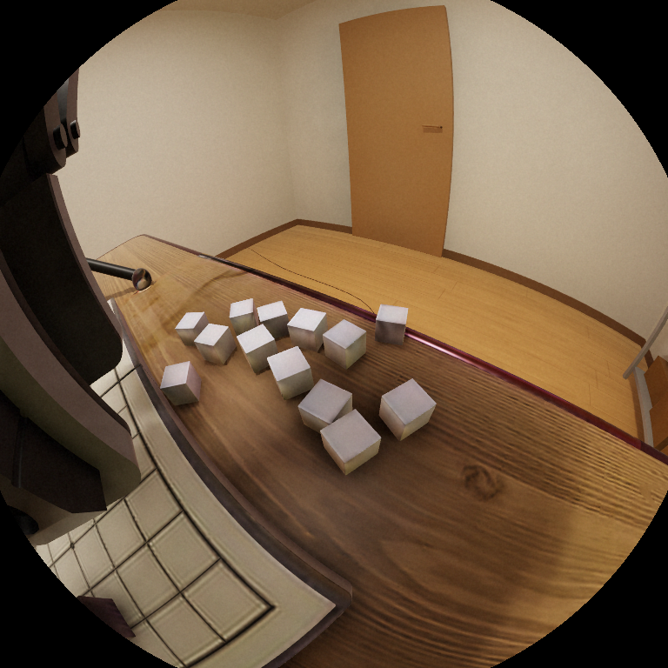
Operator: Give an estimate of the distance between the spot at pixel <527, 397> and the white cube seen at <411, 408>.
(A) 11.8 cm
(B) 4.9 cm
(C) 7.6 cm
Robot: B
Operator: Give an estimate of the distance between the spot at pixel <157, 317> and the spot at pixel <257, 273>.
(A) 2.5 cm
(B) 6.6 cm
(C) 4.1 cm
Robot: B
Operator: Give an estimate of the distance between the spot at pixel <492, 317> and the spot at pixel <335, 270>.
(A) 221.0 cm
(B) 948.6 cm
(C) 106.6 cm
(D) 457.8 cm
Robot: C
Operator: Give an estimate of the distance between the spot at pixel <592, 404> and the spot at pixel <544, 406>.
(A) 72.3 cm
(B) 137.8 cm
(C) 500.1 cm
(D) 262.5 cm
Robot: B
